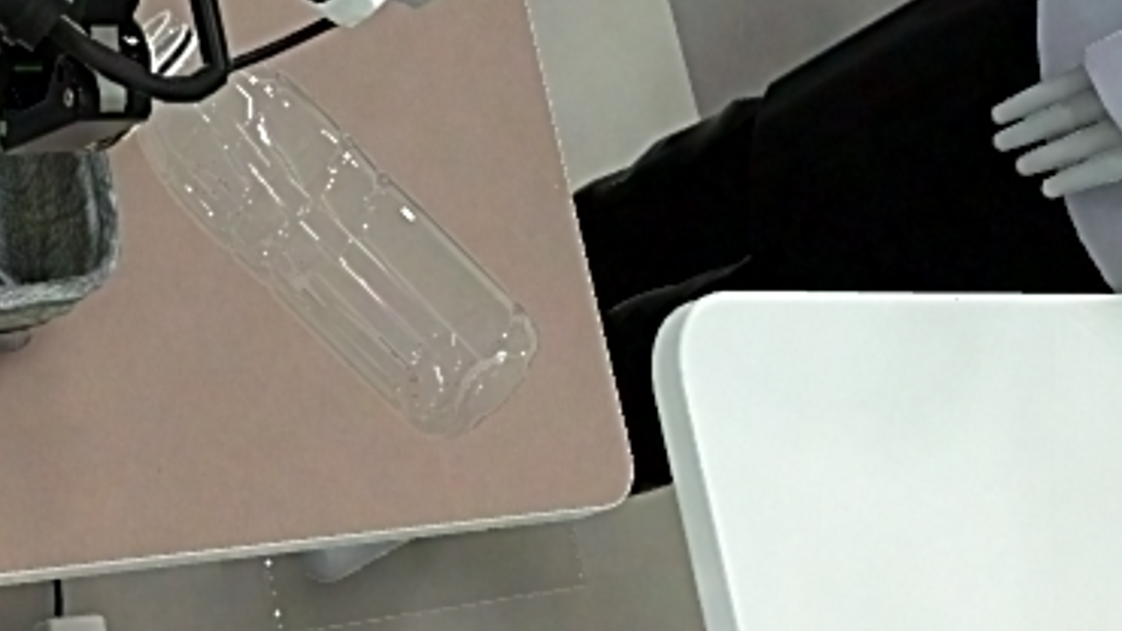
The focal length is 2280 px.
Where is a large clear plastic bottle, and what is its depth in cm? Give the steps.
Location: (380, 307)
Edges: (279, 302), (397, 182)
Span in the image = √((397 - 279)² + (302 - 182)²) = 168 px
True span ≈ 7.5 cm
Distance = focal length · true span / span in the image = 2280 · 7.5 / 168 = 101.8 cm
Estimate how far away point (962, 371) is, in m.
1.349
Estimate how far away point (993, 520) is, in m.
1.313
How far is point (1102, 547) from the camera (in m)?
1.368
